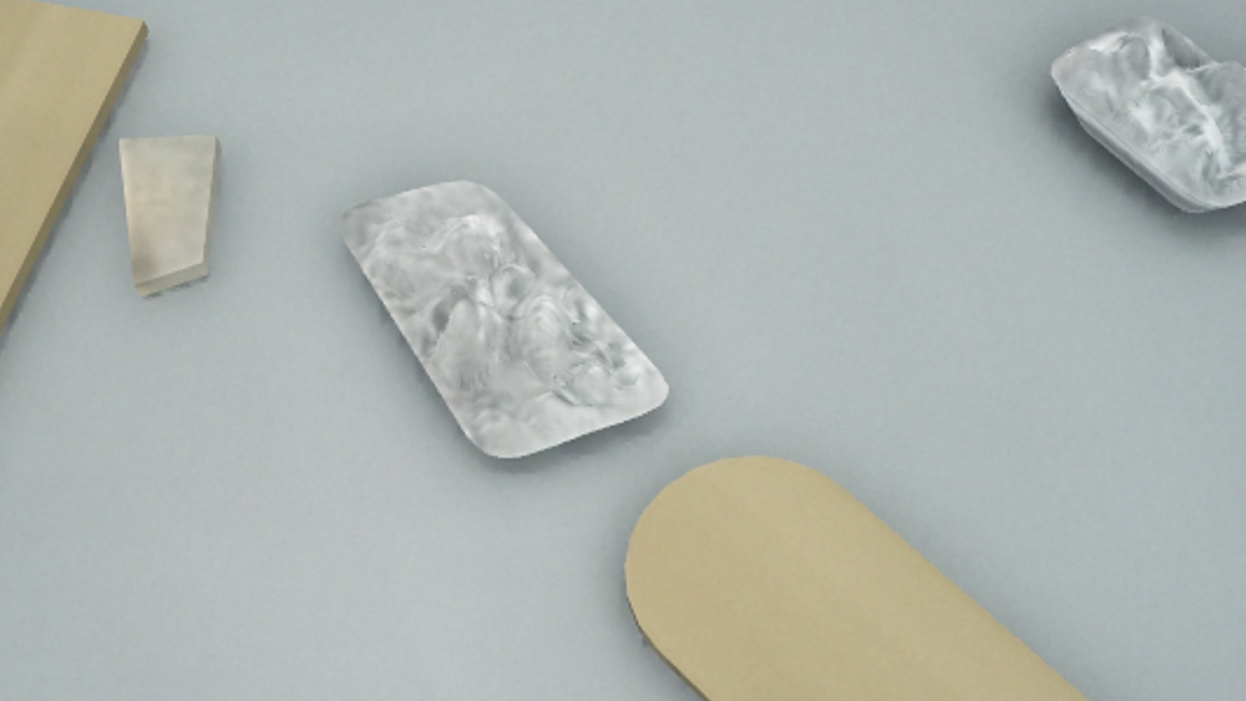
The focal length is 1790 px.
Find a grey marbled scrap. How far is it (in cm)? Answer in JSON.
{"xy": [431, 272], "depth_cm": 14.5}
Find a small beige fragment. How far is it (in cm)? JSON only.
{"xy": [155, 206], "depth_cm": 15.5}
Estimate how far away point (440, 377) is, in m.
0.142
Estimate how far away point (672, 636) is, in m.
0.131
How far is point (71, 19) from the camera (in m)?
0.165
